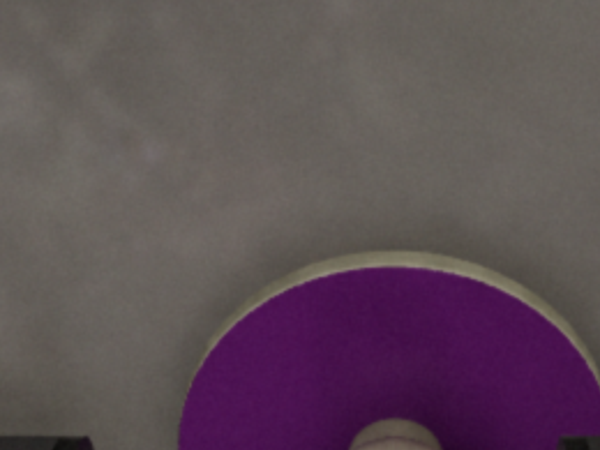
Camera distance of pixel (312, 174) in centimetres? Answer in JSON.
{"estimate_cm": 16.1}
How far away does pixel (181, 402) sit from the point where this was shot in centimetres? Answer in JSON.
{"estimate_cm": 17.3}
Given 40 cm, is pixel (421, 155) nearer the camera than that? Answer in JSON.
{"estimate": true}
Could you tell me how far apart pixel (312, 174) and pixel (162, 303) really are in centimetres? Answer in JSON.
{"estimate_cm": 2.0}
